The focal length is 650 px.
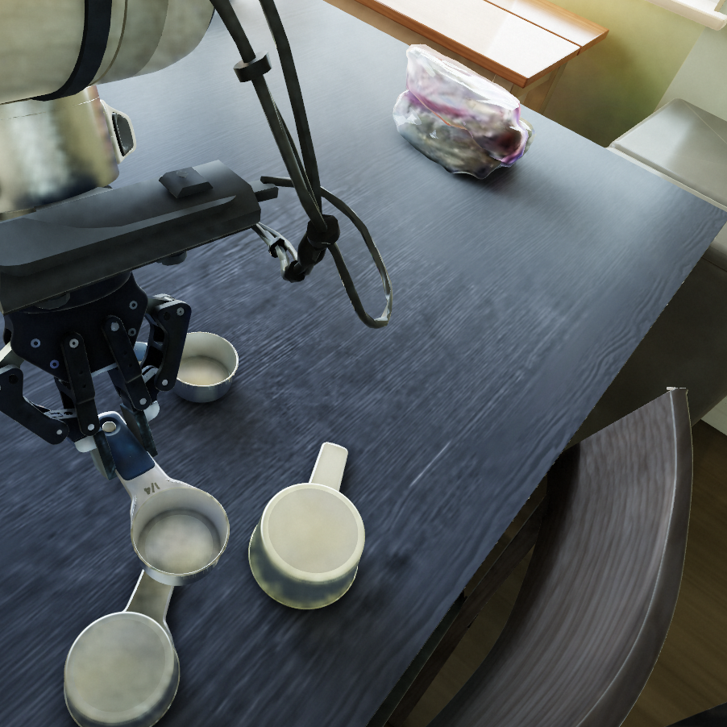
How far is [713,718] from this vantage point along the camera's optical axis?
0.662 meters

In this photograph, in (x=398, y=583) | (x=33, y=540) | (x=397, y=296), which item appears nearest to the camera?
(x=33, y=540)

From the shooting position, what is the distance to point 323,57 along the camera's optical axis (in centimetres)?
110.8

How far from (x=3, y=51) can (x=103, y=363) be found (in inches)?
8.39

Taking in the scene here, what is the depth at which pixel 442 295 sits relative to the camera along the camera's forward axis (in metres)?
0.759

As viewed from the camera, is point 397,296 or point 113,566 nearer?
point 113,566

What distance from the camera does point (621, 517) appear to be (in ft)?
1.755

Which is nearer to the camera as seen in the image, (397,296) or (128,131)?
(128,131)

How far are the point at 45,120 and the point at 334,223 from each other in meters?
0.144

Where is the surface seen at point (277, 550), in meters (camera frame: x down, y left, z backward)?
(0.133, 0.061, -0.452)

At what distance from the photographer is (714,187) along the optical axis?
4.169 feet

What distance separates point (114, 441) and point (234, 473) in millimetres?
140

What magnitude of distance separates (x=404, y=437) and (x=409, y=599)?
6.12 inches

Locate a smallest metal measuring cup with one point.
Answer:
(183, 528)

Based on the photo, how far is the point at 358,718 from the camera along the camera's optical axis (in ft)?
1.425

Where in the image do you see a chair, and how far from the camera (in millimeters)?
(559,641), 471 millimeters

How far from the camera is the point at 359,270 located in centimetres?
75.4

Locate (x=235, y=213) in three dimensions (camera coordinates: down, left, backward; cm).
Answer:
(-7.3, 6.3, -31.4)

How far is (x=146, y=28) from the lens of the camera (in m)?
0.234
